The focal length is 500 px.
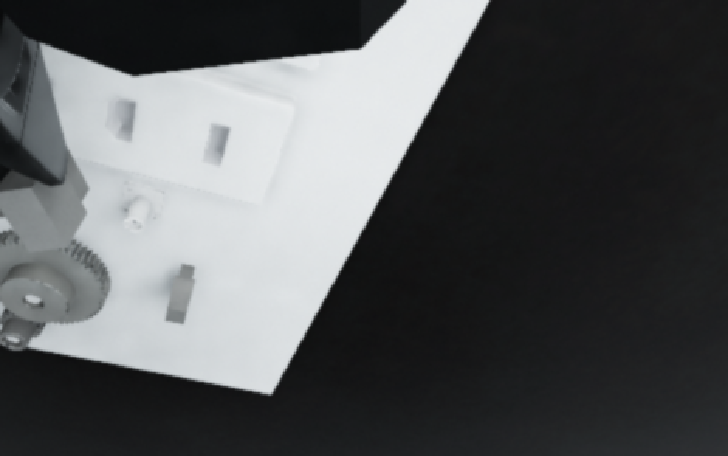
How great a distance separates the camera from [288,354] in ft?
0.988

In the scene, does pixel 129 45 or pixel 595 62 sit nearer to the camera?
pixel 129 45

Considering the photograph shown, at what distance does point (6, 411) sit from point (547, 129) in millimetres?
404

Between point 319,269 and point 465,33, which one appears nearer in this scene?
point 465,33

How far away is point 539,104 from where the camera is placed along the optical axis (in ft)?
0.690

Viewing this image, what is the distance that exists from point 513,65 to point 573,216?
89 mm

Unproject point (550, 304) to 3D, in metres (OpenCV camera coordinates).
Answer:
(0.100, 0.042, 0.297)

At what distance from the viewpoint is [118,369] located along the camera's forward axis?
0.316 m

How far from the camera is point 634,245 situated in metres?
0.270

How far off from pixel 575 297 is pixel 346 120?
17.2 centimetres

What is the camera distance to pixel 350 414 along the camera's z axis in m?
0.369

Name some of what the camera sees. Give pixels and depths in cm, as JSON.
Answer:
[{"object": "grey rectangular block", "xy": [44, 230], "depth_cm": 12.7}, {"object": "large grey gear", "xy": [6, 273], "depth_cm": 22.5}]

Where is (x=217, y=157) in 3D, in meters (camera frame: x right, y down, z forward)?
(-0.062, -0.030, 0.202)

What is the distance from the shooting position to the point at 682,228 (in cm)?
26.4

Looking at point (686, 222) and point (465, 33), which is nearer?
point (465, 33)

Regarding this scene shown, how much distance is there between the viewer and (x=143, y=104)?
0.578 ft

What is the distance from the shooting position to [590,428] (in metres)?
0.397
